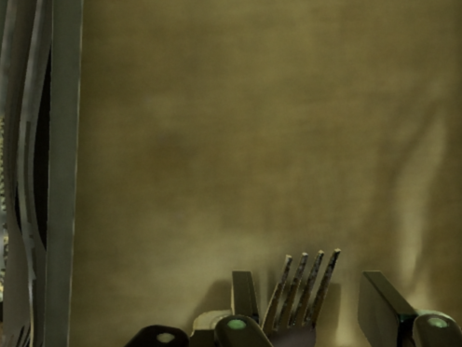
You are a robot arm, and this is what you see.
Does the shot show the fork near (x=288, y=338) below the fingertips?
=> Yes.
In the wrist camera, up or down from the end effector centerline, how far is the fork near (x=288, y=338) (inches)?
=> 1.0 inches down.
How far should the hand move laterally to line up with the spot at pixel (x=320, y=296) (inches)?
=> 0.3 inches to the right.
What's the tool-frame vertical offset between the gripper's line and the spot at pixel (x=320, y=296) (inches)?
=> 0.2 inches down.
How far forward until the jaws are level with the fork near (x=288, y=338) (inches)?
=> 0.4 inches.
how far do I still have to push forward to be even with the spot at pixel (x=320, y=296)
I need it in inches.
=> 0.2 inches.
